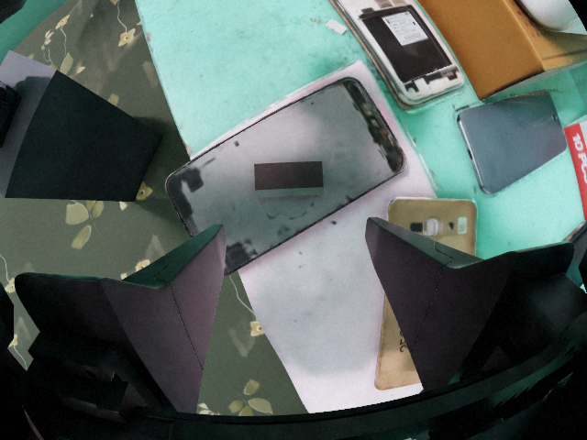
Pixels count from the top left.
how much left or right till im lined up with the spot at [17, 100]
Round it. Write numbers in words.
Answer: left: twenty-eight centimetres
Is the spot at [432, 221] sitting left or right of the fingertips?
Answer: right
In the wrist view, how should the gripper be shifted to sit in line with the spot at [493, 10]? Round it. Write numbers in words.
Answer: right: fifteen centimetres and up: fourteen centimetres
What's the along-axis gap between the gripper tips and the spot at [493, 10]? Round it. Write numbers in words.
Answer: six centimetres
